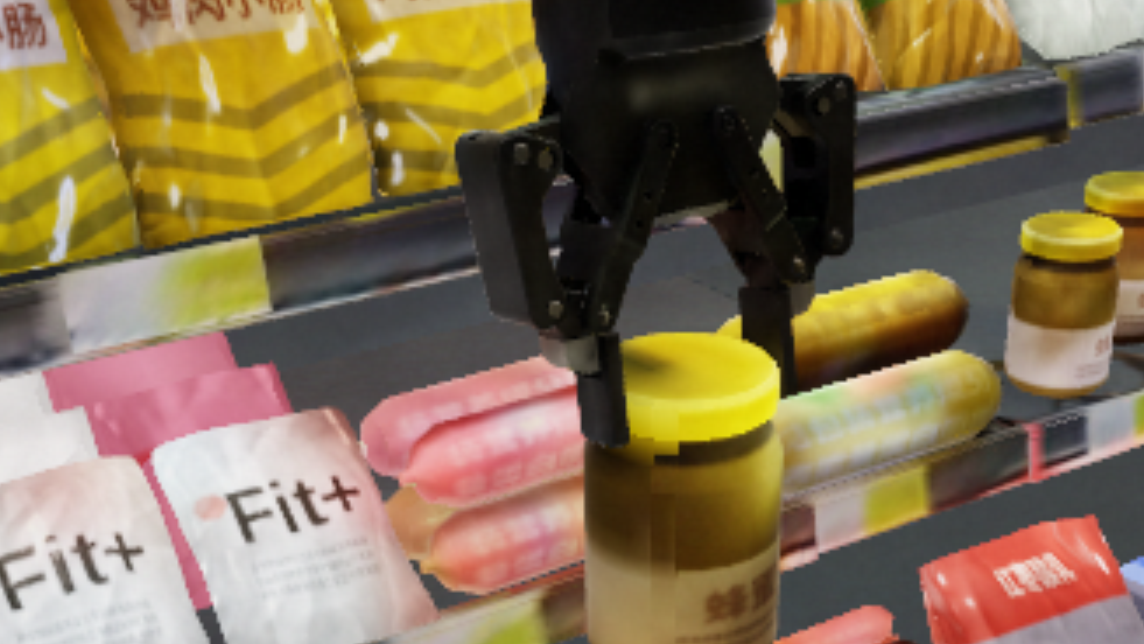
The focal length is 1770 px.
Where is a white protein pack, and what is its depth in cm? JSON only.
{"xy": [316, 554], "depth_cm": 92.5}
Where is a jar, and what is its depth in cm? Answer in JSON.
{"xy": [690, 586], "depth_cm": 59.4}
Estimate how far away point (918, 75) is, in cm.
100.5
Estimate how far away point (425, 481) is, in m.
0.945
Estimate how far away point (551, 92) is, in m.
0.542
